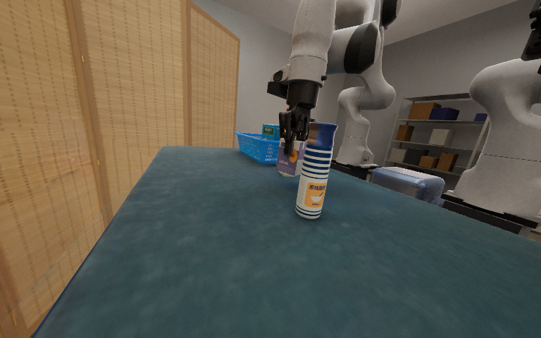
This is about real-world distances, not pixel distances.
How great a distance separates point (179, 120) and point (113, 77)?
393 mm

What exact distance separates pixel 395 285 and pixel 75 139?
137.5 centimetres

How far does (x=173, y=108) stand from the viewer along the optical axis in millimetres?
1180

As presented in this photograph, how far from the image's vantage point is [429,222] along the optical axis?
0.36 meters

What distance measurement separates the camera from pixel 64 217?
0.82m

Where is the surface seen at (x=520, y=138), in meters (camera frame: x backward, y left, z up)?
(-0.408, -0.605, 0.074)

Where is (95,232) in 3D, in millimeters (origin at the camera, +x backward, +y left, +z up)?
(-1020, 1061, -382)

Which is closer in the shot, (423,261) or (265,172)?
(423,261)

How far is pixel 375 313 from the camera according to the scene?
162 millimetres

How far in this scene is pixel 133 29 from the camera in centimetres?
95.9

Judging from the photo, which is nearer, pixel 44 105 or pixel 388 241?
pixel 388 241

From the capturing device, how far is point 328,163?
0.962 feet

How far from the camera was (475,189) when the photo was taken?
1.546 ft

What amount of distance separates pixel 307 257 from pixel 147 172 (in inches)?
18.76

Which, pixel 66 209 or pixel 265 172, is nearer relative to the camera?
pixel 265 172

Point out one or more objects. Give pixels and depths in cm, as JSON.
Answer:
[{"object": "blue basket", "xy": [244, 139], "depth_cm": 83.0}]

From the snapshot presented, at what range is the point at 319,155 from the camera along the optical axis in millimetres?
285

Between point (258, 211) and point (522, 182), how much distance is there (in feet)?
2.12
